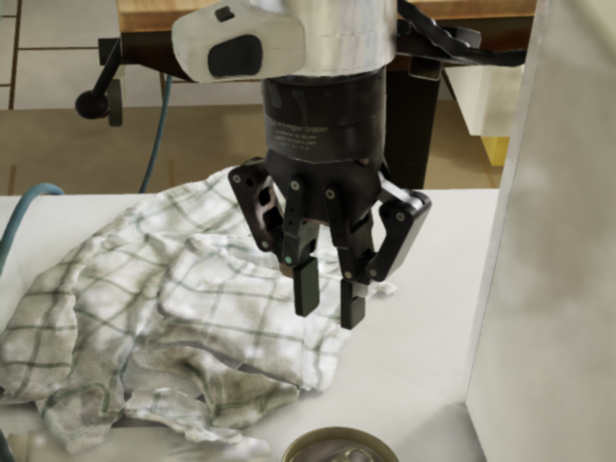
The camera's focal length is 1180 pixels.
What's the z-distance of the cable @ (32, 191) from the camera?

around 89.9 centimetres

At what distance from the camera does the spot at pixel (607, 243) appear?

around 53.1 centimetres

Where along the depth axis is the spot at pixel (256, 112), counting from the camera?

around 248.0 centimetres

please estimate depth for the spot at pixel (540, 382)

around 62.3 centimetres

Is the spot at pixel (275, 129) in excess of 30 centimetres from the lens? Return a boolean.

true

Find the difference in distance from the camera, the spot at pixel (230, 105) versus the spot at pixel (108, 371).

around 173.3 centimetres

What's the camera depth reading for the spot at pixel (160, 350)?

around 78.3 centimetres

